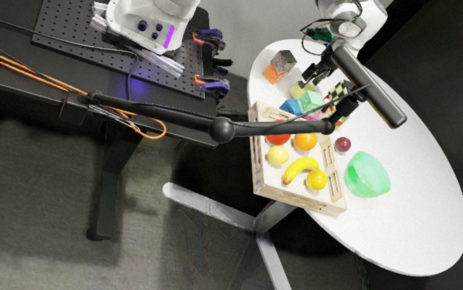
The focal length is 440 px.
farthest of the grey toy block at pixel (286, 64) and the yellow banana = The grey toy block
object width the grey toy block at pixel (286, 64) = 0.08 m
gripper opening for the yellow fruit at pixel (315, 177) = 0.06 m
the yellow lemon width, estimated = 0.06 m
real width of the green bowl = 0.14 m
